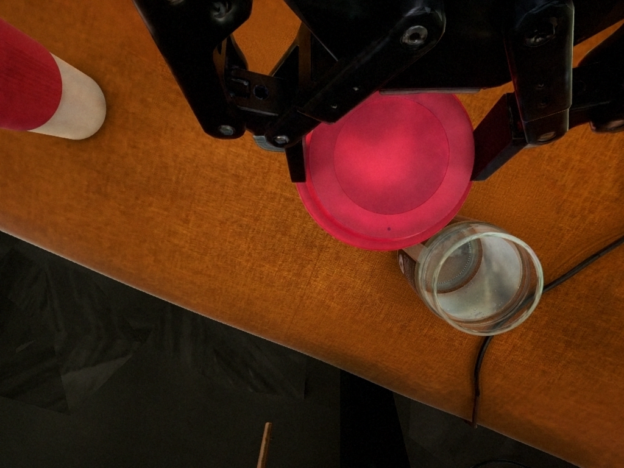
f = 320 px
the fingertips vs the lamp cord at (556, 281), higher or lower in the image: higher
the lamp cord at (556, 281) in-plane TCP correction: 200 millimeters right and 40 millimeters down
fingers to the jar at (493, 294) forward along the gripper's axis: 134 millimeters
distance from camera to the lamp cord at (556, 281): 312 millimeters
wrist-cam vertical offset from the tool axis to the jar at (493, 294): 54 millimeters down
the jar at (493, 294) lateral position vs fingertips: 121 millimeters right
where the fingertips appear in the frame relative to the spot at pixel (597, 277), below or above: above
